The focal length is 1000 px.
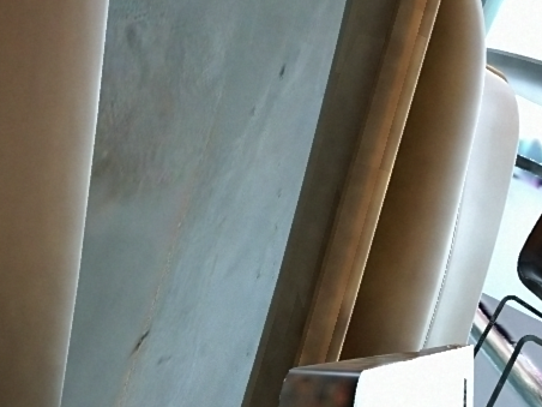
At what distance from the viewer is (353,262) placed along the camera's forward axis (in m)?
0.17

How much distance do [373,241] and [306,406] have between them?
92mm

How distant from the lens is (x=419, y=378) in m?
0.14

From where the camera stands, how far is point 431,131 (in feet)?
0.57

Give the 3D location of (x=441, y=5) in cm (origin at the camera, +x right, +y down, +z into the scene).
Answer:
(2.9, -3.3, 17.4)

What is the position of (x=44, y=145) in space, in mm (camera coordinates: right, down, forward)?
(-20, -5, 88)

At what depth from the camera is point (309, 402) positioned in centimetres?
8.1

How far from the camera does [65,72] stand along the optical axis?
0.09 m

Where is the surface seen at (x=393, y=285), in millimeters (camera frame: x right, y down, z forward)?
(21, 14, 174)

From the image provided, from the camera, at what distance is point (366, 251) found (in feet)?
0.55

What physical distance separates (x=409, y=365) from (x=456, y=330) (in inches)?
13.11

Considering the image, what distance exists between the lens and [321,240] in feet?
0.57

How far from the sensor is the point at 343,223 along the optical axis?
0.552ft

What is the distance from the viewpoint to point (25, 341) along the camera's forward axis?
92 millimetres
